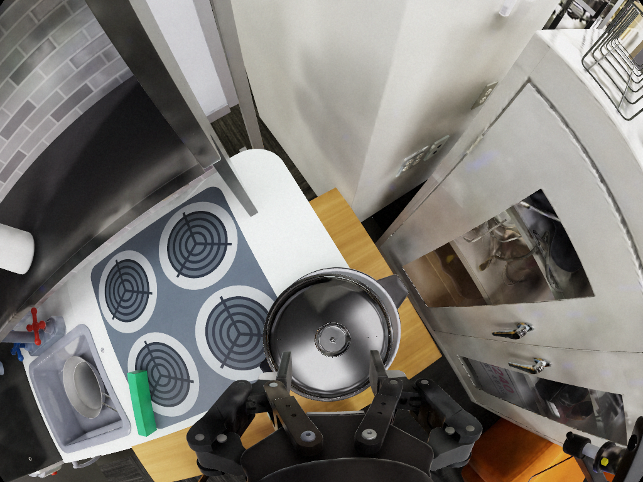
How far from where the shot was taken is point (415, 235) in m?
0.767

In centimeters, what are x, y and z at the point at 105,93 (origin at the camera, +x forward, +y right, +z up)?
(15.7, -18.2, 12.5)

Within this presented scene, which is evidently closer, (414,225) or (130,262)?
(130,262)

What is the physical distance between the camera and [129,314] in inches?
12.14

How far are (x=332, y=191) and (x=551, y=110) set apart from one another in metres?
0.739

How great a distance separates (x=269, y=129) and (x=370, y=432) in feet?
4.721

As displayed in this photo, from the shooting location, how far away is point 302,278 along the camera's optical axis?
0.260 metres

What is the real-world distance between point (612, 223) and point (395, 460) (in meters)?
0.365

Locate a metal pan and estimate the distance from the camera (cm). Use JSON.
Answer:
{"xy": [89, 386], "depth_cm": 33.6}

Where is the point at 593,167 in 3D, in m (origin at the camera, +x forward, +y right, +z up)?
(0.203, 0.322, 0.087)

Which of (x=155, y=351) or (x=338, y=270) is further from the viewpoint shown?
(x=155, y=351)

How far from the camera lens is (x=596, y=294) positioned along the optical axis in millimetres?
257

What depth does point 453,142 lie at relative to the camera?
0.931 m

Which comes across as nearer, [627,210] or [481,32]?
[627,210]

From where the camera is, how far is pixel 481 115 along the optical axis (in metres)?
0.333

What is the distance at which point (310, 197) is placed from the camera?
126.0cm

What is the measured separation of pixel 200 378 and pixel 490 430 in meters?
1.247

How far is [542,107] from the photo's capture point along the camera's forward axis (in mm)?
228

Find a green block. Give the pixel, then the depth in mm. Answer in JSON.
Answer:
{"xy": [136, 384], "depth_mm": 259}
